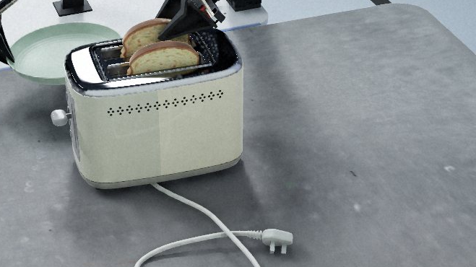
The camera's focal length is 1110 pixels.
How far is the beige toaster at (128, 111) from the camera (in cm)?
159.2
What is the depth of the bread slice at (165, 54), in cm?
156.4
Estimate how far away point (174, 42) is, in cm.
155.0
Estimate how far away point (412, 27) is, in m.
1.994
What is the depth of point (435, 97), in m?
1.795
